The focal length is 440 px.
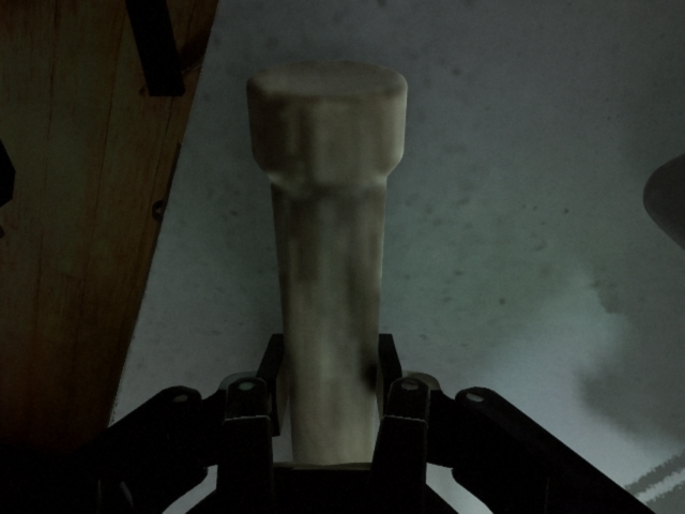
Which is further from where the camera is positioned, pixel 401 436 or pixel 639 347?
pixel 639 347

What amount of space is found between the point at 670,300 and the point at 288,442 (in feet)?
0.691

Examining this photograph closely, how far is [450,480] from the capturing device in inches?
11.00

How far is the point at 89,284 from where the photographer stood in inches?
55.09

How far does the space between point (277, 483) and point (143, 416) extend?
0.044 meters

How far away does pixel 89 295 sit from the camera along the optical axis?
56.10 inches

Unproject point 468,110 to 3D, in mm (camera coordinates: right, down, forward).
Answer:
(43, -50, 150)

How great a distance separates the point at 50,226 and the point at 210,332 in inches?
52.29

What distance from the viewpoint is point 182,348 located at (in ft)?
0.732

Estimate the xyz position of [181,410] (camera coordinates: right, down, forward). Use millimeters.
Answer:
(-44, 42, 122)

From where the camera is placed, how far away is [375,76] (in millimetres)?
108

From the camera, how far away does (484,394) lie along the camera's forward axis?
0.422 ft

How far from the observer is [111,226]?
50.08 inches

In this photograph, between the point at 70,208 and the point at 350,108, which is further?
the point at 70,208

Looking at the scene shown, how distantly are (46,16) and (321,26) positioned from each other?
114.6 cm

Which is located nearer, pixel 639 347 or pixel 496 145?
pixel 496 145

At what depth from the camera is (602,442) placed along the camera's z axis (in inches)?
9.84
